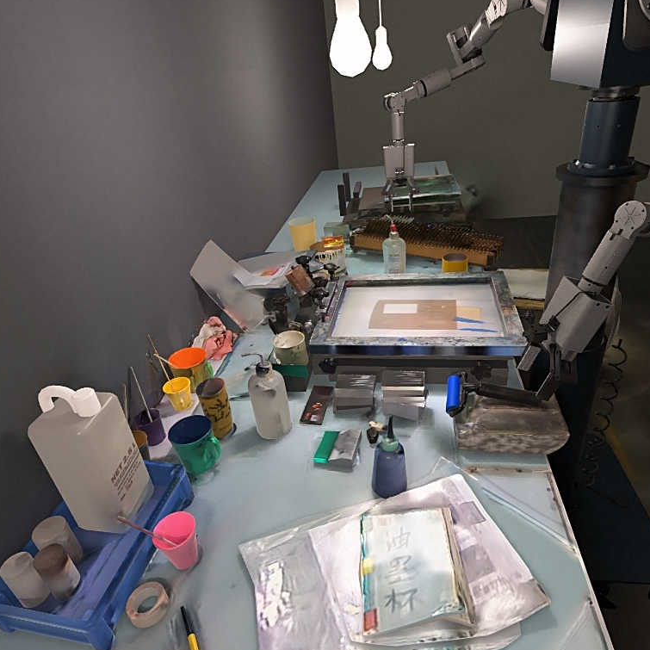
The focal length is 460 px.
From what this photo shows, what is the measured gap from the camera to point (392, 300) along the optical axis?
131.2cm

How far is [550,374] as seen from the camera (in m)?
0.79

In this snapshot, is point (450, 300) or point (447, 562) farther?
point (450, 300)

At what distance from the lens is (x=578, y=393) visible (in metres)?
1.11

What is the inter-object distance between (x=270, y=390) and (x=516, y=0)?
106.3 cm

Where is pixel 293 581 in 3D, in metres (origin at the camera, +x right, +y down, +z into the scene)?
(-0.050, 0.405, 0.727)

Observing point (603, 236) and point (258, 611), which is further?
point (603, 236)

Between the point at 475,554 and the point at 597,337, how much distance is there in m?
0.60

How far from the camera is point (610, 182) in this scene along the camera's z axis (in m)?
0.86

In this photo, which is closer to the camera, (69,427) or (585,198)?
(69,427)

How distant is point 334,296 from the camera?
4.328 ft

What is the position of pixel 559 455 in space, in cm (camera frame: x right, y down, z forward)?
(61.6, 34.4, 121.1)

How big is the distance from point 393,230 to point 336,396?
747 mm

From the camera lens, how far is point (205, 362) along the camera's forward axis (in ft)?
3.91

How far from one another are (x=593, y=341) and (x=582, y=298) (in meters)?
0.38

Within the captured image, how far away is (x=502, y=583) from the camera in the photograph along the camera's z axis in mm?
687

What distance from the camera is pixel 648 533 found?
1.25m
